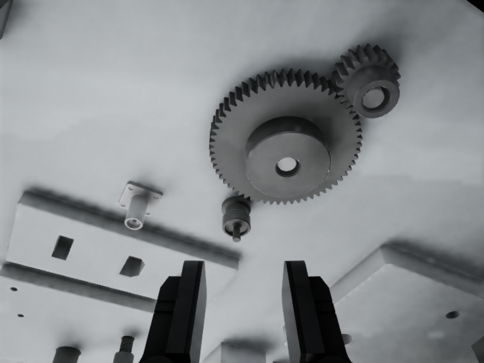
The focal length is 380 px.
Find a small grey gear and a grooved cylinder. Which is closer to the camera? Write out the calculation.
Small grey gear: pixel (379, 69), depth ≈ 13.1 cm
Grooved cylinder: pixel (232, 220), depth ≈ 17.8 cm
Compare the depths: 13.1 < 17.8
Closer: small grey gear
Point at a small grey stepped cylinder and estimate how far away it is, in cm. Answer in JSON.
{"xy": [121, 355], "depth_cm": 25.1}
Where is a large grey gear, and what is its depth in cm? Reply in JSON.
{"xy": [274, 109], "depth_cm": 14.5}
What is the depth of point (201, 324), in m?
0.13
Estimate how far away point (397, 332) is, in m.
0.26
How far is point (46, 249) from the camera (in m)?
0.20
